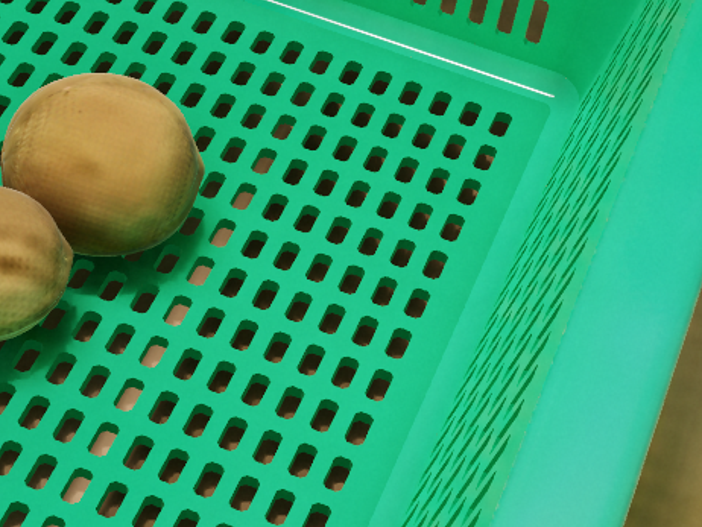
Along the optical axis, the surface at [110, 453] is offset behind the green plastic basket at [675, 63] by 6 cm.
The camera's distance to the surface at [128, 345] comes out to 41 cm.
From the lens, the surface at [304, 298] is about 42 cm away.
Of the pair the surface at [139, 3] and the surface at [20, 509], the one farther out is the surface at [139, 3].
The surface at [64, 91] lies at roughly 40 cm from the camera.
